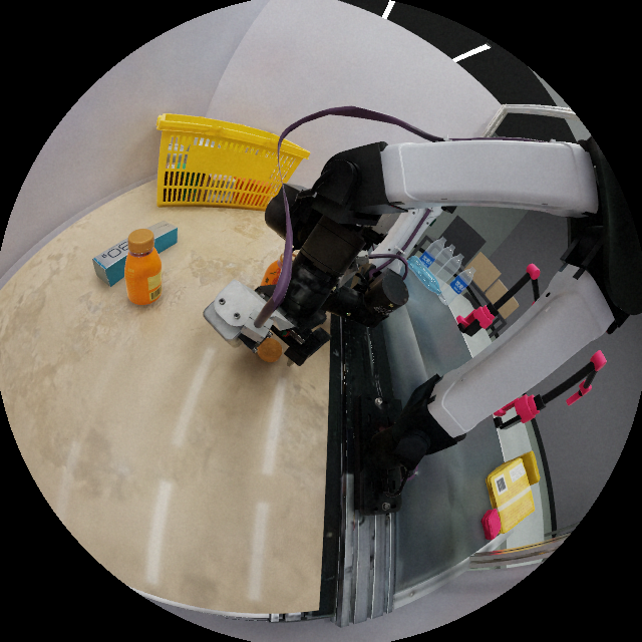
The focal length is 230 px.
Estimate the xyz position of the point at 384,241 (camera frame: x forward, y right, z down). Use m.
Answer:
(0.420, 0.127, -0.159)

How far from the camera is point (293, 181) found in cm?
82.0

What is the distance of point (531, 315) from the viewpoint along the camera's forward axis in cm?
13.2

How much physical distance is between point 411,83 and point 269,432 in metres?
1.16

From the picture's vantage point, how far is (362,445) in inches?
11.54

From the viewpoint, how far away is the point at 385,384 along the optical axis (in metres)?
0.42

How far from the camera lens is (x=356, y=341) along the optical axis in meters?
0.47

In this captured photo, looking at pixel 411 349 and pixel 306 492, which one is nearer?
pixel 306 492

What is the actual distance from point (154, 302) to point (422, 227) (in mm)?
490

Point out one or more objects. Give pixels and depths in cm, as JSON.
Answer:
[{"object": "yellow packet", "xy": [502, 491], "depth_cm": 31.2}, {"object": "yellow plastic basket", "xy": [233, 164], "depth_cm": 47.2}, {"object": "orange bottle", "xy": [141, 272], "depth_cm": 24.3}]

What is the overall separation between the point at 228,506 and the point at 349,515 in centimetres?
16.3

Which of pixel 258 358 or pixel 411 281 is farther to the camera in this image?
pixel 411 281

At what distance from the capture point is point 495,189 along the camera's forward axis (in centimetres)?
11.0

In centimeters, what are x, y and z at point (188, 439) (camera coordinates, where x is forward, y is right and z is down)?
(21.4, -16.1, 14.4)

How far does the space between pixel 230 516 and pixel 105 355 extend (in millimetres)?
264

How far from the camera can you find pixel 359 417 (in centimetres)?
33.0

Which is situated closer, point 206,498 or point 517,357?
point 517,357

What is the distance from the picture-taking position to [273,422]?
0.28 meters
